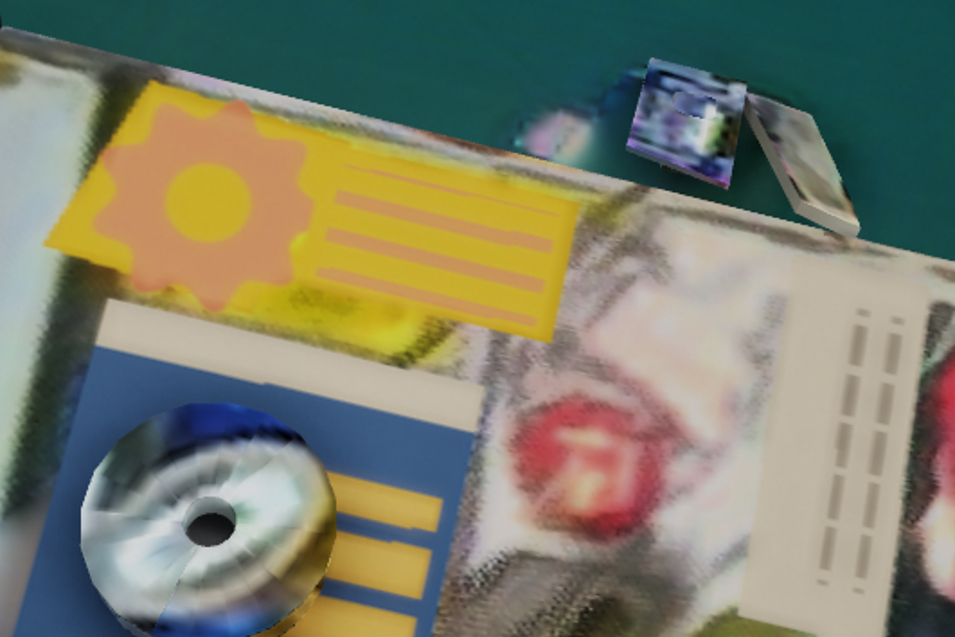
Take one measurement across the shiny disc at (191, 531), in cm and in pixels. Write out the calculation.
Physical span ≈ 3.8 cm
Endpoints: (81, 531), (336, 531)
Span in pixels = 336 - 81 = 255 px
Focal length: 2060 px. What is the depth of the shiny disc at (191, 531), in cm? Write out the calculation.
Distance = focal length · physical span / span in pixels = 2060 · 3.8 / 255 = 30.7 cm
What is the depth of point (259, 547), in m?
0.31
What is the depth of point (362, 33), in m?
0.38
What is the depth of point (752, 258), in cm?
34.9
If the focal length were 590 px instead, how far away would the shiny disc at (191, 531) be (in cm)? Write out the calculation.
Distance = focal length · physical span / span in pixels = 590 · 3.8 / 255 = 8.8 cm
